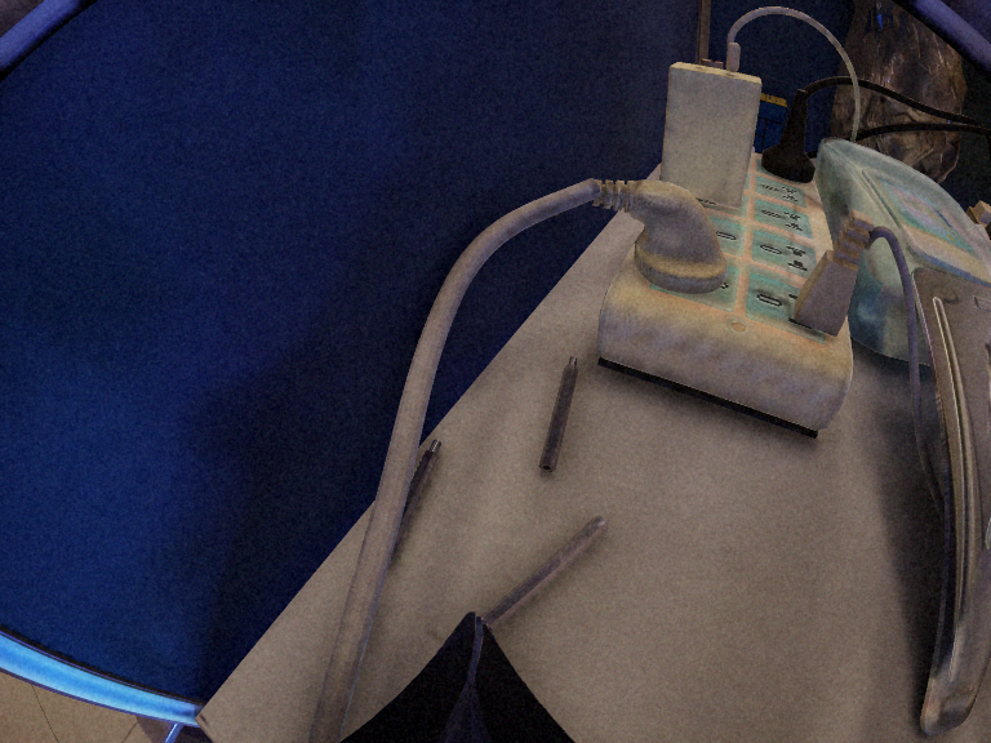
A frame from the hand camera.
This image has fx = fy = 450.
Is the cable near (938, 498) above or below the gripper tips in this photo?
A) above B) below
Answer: A
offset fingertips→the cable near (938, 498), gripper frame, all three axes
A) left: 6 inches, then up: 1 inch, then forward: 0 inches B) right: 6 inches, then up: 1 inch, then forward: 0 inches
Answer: B
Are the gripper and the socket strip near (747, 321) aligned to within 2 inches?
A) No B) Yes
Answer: A
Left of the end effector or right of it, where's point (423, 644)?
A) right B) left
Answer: B
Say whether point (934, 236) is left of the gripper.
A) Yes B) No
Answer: B
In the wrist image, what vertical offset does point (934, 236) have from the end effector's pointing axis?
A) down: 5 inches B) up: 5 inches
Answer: B
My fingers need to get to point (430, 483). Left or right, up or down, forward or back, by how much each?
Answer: left: 1 inch, then up: 1 inch, then forward: 2 inches
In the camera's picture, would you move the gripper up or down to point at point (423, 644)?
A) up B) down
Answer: B
